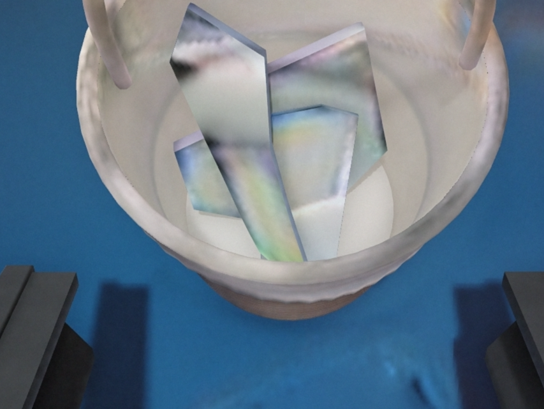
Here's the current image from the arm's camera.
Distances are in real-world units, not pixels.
How far off is the spot at (x=166, y=192) from the spot at (x=235, y=137)?
Answer: 22 mm
What's the distance to the spot at (x=235, y=137) from the camera position?
Answer: 141 mm
If I'm looking through this camera, how far away is the spot at (x=166, y=192)?
Answer: 151 mm
Distance of the spot at (x=178, y=52) from the lens?
Answer: 133 mm
ok so the spot at (x=430, y=46) and the spot at (x=291, y=34), which one is further away from the camera in this shot
Answer: The spot at (x=291, y=34)
camera to the spot at (x=430, y=117) distance pls
Answer: 140 mm
please estimate depth for the spot at (x=284, y=312)
Answer: 149 mm
